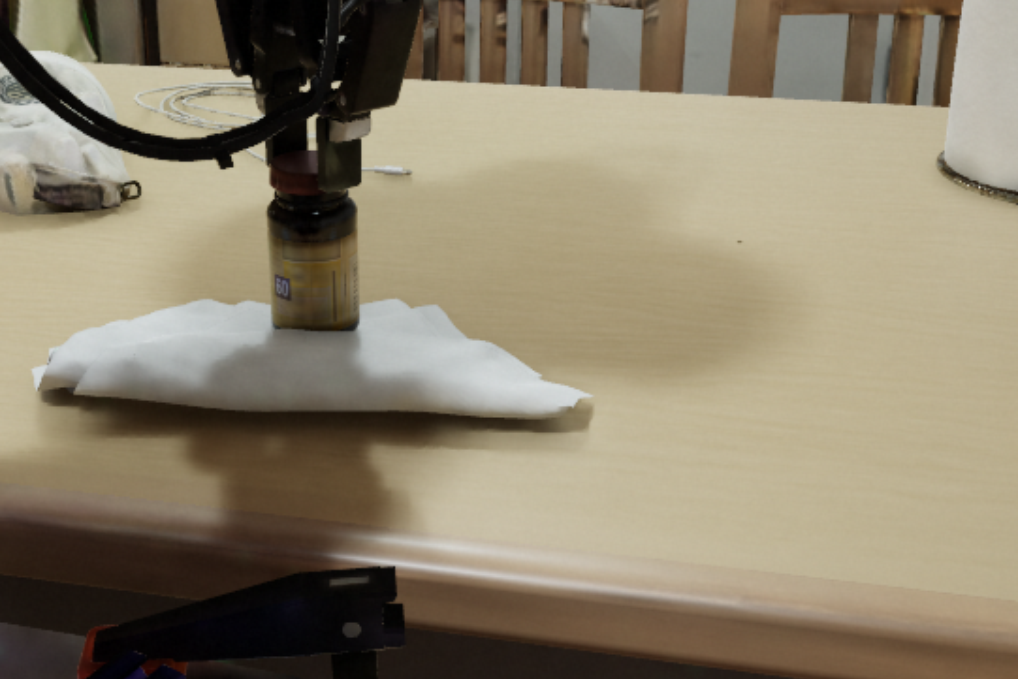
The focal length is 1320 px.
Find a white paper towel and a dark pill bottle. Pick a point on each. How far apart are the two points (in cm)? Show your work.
White paper towel: at (113, 354), depth ~ 62.1 cm
Dark pill bottle: at (309, 273), depth ~ 65.4 cm
Gap in the image plane ~ 9.6 cm
Depth gap = 65.4 - 62.1 = 3.3 cm
Distance = sqrt(gap in the image plane**2 + depth gap**2) = sqrt(9.6**2 + 3.3**2) = 10.2 cm
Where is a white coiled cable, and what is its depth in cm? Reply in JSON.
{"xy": [234, 83], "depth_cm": 118.0}
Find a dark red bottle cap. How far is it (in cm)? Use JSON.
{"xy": [290, 177], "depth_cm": 64.1}
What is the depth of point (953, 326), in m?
0.720
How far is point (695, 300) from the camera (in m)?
0.753
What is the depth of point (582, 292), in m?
0.763
